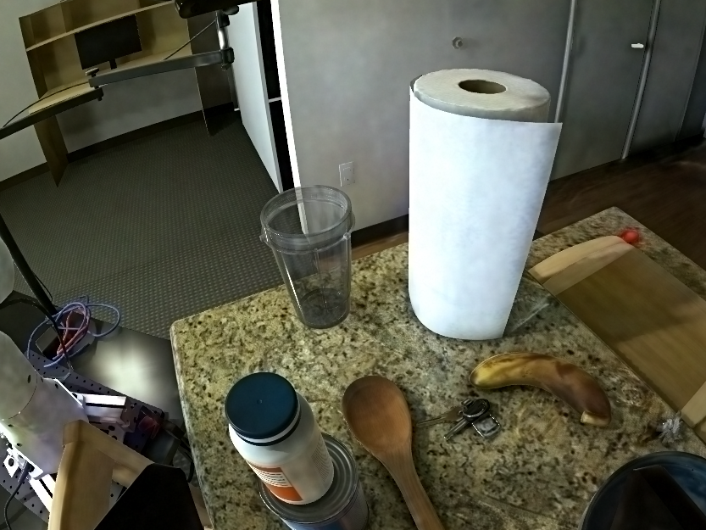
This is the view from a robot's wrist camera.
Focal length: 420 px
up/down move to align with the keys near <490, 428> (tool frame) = down by 18.3 cm
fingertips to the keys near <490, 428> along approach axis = 30.7 cm
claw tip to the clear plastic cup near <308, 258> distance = 36.5 cm
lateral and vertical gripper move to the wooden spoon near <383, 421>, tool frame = left by 2.3 cm, then down by 17.3 cm
